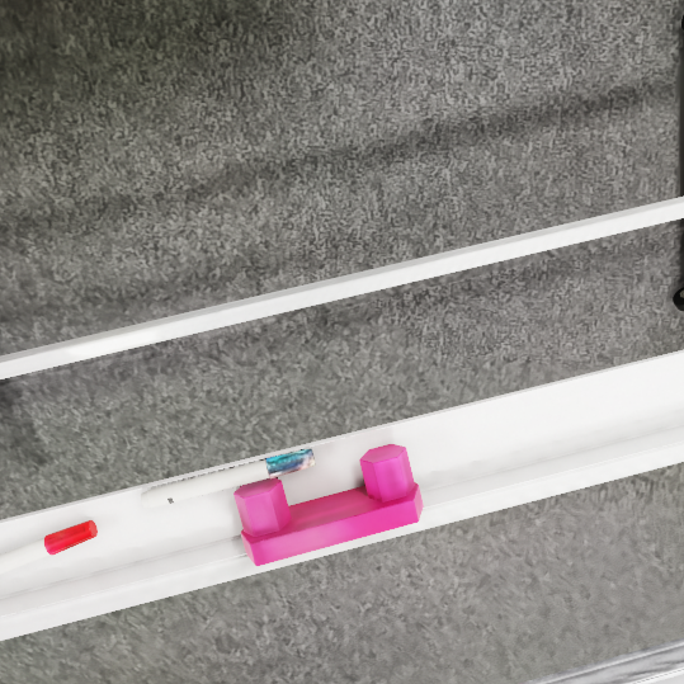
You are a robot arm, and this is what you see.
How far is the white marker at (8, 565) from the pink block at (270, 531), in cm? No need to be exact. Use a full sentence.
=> A straight line from the white marker at (8, 565) to the pink block at (270, 531) would be 20 centimeters long.
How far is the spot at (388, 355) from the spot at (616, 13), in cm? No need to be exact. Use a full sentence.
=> A straight line from the spot at (388, 355) to the spot at (616, 13) would be 66 centimeters long.
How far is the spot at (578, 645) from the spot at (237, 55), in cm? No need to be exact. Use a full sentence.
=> A straight line from the spot at (578, 645) to the spot at (237, 55) would be 147 centimeters long.
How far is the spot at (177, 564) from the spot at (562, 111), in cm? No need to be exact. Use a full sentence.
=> A straight line from the spot at (177, 564) to the spot at (562, 111) would be 92 centimeters long.
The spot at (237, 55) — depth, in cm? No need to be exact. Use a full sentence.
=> The spot at (237, 55) has a depth from the camera of 110 centimeters.
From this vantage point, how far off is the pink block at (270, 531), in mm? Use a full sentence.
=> The depth of the pink block at (270, 531) is 600 millimeters.
